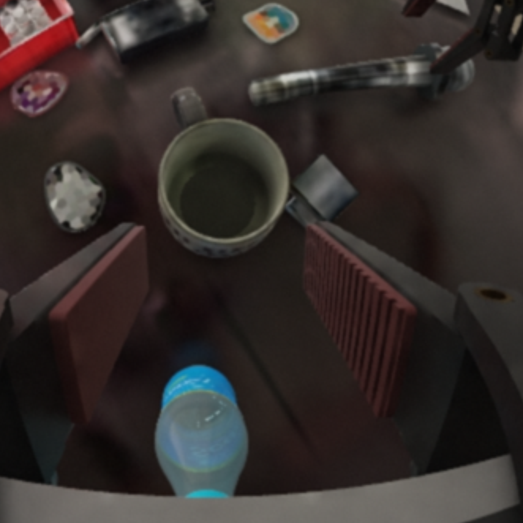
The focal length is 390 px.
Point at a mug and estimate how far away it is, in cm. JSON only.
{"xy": [242, 185], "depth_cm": 36.1}
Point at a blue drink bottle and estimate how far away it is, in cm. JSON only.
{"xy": [206, 400], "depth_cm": 24.1}
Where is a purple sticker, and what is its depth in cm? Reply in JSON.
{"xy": [40, 100], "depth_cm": 36.0}
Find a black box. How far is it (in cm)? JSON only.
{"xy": [168, 24], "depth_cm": 35.2}
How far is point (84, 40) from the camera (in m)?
0.359
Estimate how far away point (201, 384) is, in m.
0.280
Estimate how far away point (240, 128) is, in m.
0.286
